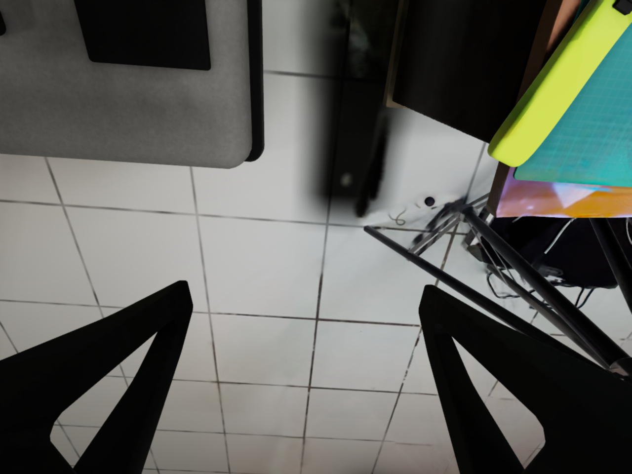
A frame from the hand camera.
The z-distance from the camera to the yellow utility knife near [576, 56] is 17 centimetres.
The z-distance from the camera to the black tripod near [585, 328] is 34 centimetres.
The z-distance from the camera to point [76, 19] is 36 centimetres.
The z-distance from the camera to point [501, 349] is 7 centimetres.
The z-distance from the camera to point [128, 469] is 8 centimetres.
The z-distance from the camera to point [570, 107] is 19 centimetres.
